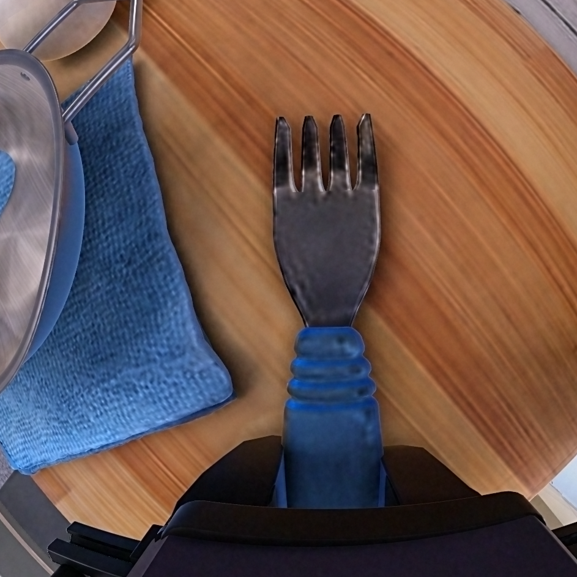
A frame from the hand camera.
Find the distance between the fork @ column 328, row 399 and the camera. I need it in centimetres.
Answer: 7.4 centimetres
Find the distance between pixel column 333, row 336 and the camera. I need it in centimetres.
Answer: 7.6 centimetres
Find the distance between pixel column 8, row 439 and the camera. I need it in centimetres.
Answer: 9.9 centimetres
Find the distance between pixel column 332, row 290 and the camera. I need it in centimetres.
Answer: 8.1 centimetres
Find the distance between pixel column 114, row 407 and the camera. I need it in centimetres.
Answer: 8.9 centimetres
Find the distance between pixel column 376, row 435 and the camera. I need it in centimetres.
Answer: 7.4 centimetres
